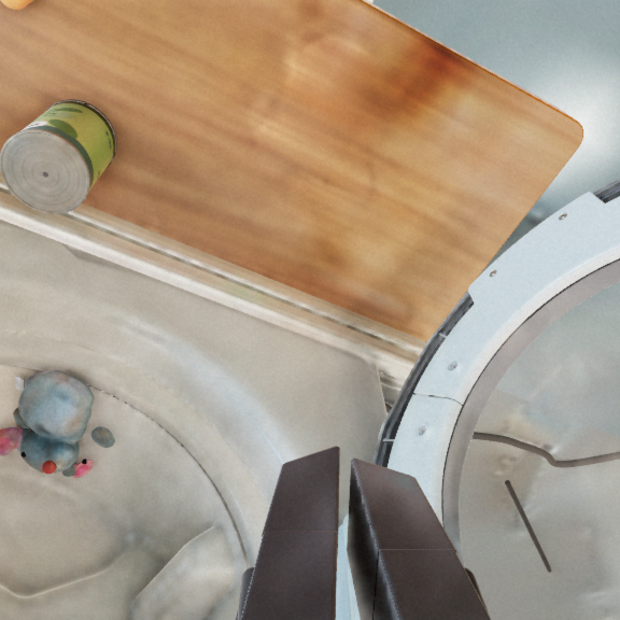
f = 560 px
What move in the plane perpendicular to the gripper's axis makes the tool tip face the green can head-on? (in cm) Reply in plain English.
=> 12.5 cm to the left and 5.5 cm up to line up with the green can.
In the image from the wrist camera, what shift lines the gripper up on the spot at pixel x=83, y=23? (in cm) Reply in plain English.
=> 11.7 cm to the left and 11.3 cm up to line up with the spot at pixel x=83, y=23.
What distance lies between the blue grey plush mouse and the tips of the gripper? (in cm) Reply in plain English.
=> 20.5 cm in a straight line.
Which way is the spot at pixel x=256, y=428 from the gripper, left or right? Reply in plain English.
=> Confirmed: left.
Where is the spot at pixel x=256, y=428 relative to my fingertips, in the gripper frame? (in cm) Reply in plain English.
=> The hand-frame displacement from the fingertips to the spot at pixel x=256, y=428 is 2.7 cm to the left, 7.9 cm down and 14.3 cm forward.
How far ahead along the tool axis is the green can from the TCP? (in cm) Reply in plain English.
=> Roughly 18.1 cm ahead of the tips.
